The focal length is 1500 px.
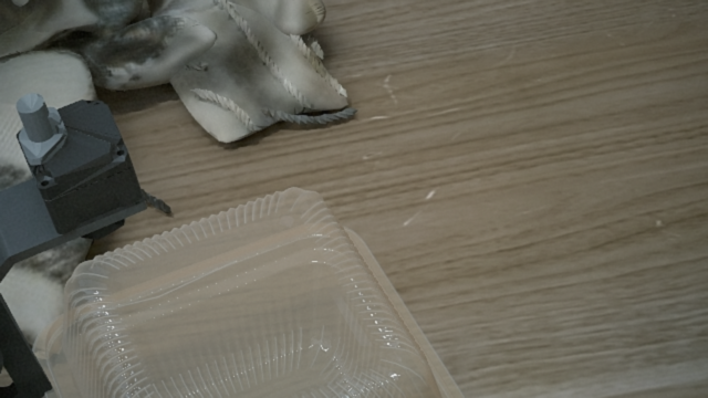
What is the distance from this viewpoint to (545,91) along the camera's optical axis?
66.7cm

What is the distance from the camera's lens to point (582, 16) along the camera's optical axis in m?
0.702

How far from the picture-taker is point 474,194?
0.624 m

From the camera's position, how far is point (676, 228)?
23.77 inches

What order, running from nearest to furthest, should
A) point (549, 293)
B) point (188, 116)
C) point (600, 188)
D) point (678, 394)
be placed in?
point (678, 394), point (549, 293), point (600, 188), point (188, 116)

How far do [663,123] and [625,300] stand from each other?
103mm

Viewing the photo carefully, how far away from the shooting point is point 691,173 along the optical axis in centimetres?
62.5

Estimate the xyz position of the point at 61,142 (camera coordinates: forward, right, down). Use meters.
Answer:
(0.393, -0.077, -0.015)

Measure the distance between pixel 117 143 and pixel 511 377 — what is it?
0.715ft

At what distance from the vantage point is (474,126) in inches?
25.72

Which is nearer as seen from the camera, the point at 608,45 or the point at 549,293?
the point at 549,293

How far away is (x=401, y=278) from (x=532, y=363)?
6.6 cm

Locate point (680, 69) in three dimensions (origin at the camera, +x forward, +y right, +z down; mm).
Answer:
(672, 146, -58)

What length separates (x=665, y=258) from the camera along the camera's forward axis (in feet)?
1.945

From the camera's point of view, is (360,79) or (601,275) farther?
(360,79)

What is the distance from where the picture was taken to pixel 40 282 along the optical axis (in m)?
0.579

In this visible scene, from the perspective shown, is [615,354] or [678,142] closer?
[615,354]

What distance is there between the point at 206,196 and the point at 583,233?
6.22 inches

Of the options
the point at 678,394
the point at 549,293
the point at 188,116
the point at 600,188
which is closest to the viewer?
the point at 678,394

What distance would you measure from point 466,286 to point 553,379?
5.6cm

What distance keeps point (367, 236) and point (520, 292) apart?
0.224 feet

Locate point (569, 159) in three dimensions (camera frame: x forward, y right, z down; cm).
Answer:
(63.5, 9.1, -1.7)

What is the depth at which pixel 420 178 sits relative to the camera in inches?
24.90
